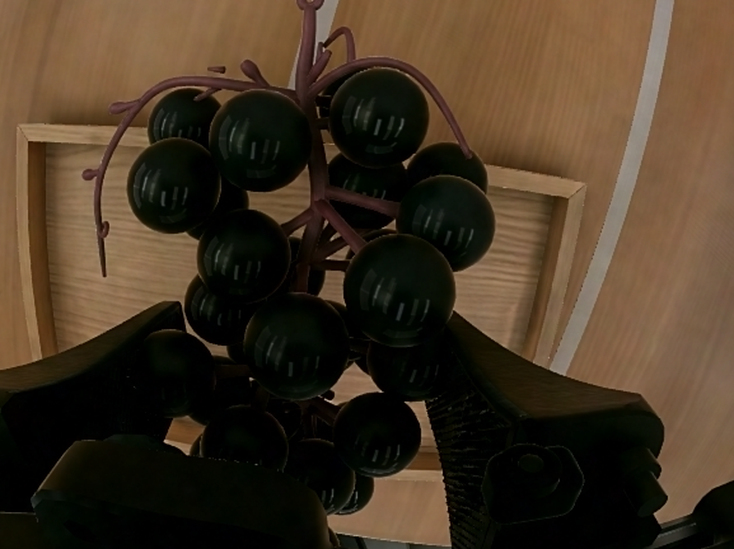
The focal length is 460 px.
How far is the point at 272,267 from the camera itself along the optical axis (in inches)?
3.66

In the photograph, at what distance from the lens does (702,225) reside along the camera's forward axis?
21.2 centimetres

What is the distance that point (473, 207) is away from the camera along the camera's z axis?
8.8 centimetres

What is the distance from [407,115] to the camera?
0.273 ft

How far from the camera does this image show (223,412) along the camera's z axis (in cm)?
9.9

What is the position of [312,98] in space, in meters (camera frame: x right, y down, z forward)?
(-0.012, -0.038, 0.096)

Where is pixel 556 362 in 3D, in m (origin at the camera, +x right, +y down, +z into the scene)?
(0.101, 0.048, 0.233)

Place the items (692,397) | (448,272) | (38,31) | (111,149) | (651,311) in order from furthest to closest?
(692,397) → (651,311) → (38,31) → (111,149) → (448,272)

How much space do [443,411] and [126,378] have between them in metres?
0.07

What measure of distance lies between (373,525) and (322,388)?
0.23 meters

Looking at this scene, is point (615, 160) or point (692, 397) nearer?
point (615, 160)

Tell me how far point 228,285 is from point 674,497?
0.37 metres

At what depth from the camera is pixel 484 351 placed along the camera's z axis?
88mm

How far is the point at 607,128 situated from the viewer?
196mm

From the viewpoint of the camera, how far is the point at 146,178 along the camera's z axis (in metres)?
0.08

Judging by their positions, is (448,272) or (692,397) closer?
(448,272)

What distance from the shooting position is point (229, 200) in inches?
4.25

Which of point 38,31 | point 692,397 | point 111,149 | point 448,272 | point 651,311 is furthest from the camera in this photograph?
point 692,397

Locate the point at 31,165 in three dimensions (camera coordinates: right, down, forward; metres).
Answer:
(-0.157, -0.048, 0.173)

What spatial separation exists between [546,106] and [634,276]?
10.3cm

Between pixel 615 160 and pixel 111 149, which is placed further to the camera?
pixel 615 160

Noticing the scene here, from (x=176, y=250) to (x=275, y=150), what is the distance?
138 millimetres

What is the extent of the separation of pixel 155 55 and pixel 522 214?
0.18 meters
